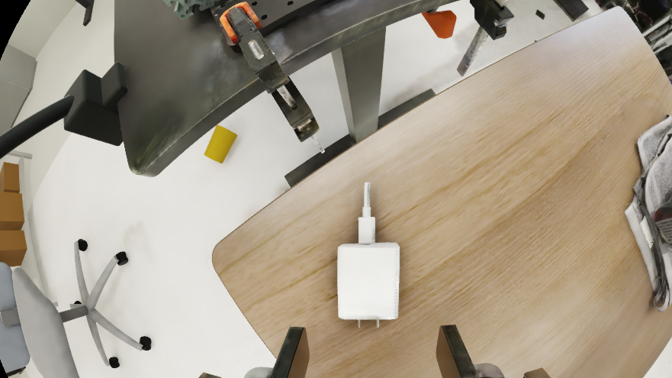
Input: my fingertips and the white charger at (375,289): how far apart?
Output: Around 0.040 metres
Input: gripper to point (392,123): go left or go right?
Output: Right
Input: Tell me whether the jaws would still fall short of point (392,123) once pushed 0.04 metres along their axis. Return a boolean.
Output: True
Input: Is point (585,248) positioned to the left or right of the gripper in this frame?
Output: Right
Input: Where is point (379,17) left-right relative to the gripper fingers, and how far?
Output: Right: 0.008 metres
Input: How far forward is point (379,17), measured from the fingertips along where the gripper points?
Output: Around 0.119 metres
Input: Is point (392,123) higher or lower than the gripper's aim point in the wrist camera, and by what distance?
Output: Up: 0.106 metres
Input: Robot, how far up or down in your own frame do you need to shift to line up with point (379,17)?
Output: Up: 0.204 metres
